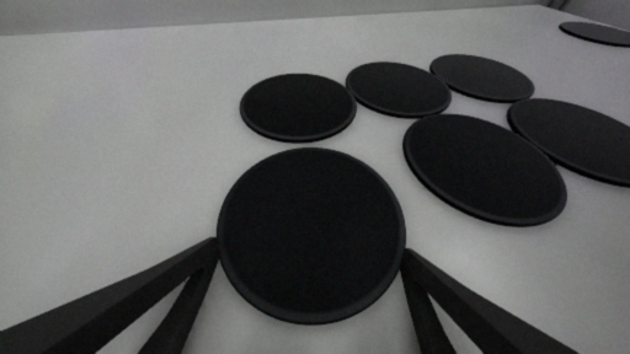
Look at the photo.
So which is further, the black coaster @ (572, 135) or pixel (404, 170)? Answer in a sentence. When the black coaster @ (572, 135) and pixel (404, 170) are compared by camera distance, the farther is the black coaster @ (572, 135).
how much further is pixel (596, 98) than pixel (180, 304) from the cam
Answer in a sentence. The camera's distance to pixel (596, 98) is greater than its distance to pixel (180, 304) by 13.6 centimeters.
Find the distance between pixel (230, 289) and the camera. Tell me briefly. In camera coordinates, pixel (230, 289) has a depth of 10.1 centimeters.
